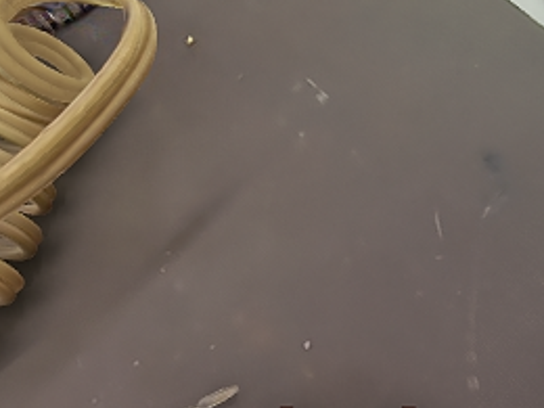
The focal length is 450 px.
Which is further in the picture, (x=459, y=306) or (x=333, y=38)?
(x=333, y=38)

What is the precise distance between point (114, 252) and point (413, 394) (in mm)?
109

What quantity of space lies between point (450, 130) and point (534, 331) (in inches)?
2.98

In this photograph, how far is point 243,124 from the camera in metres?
0.173

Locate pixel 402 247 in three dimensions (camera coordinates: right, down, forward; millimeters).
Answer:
(45, 15, 148)

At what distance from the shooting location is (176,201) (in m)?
0.165

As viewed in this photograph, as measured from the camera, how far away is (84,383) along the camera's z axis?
147 millimetres

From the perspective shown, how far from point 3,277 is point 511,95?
17.9 cm

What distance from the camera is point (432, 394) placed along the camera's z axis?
129mm

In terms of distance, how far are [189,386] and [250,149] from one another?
8.3 cm

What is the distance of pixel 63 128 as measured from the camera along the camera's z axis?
112 mm

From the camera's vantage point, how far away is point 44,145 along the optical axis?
111mm

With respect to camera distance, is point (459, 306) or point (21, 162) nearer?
point (21, 162)

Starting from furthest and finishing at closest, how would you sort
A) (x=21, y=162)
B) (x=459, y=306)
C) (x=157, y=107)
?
(x=157, y=107), (x=459, y=306), (x=21, y=162)

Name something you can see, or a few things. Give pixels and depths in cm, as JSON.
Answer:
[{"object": "beige hose", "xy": [21, 174], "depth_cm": 11.1}]

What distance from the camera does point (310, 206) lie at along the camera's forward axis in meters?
0.158

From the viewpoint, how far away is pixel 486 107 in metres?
0.162

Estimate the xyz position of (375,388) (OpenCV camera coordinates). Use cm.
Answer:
(3.3, 5.8, 13.3)
